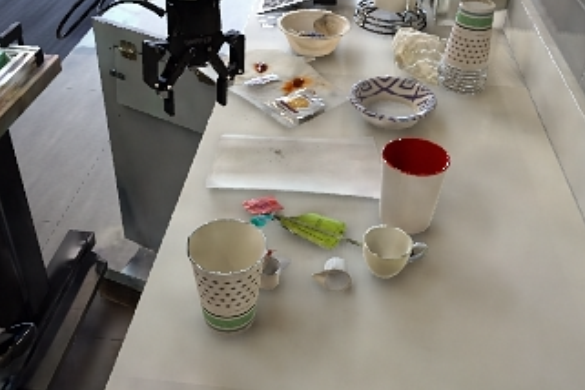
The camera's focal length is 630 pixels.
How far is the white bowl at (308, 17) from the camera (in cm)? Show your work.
True size: about 12.5 cm
Edges: (284, 32), (346, 32)
Apparent size = 346 - 284 = 62 px
Depth = focal length * true size / apparent size = 630 * 12.5 / 62 = 127.0 cm
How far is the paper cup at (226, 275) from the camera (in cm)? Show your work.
True size: about 13.2 cm
Edges: (226, 218), (226, 334)
Apparent size = 334 - 218 = 116 px
Depth = focal length * true size / apparent size = 630 * 13.2 / 116 = 71.7 cm
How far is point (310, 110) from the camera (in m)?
1.123
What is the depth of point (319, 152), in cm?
102.7
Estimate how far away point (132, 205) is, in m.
1.868
